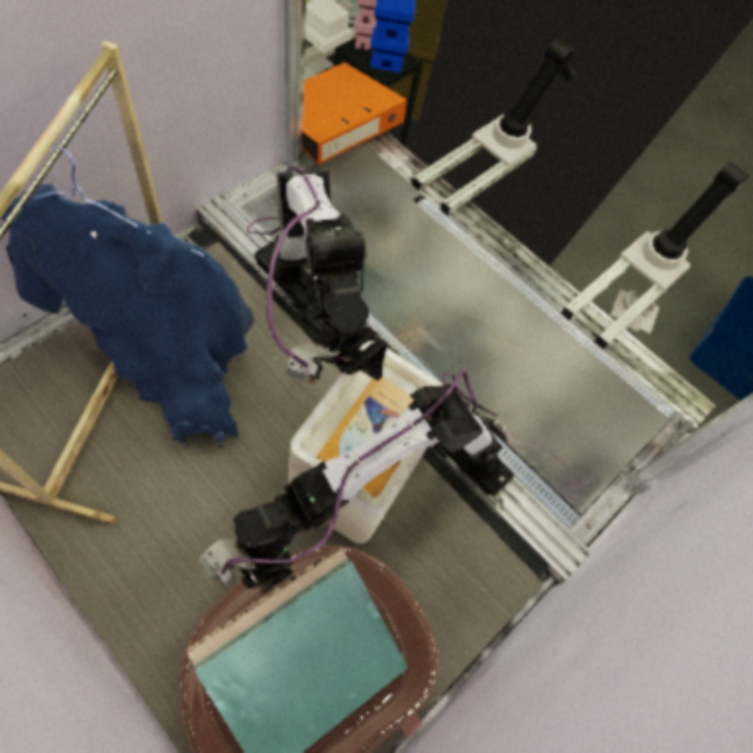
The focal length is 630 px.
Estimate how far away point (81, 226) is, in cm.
109.7
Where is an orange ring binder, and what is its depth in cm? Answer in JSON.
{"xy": [355, 99], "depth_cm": 179.6}
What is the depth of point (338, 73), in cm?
188.2
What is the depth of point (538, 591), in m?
1.310
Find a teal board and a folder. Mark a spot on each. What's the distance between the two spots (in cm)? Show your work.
Teal board: pixel (281, 704), depth ≈ 107.0 cm
Folder: pixel (306, 575), depth ≈ 110.6 cm
Difference in the image plane ≈ 21.2 cm
Depth difference = 110.6 - 107.0 = 3.6 cm
Total distance = √(difference in the image plane² + depth difference²) = √(21.2² + 3.6²) = 21.5 cm
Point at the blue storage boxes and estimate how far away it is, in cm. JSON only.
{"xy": [391, 40], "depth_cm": 183.6}
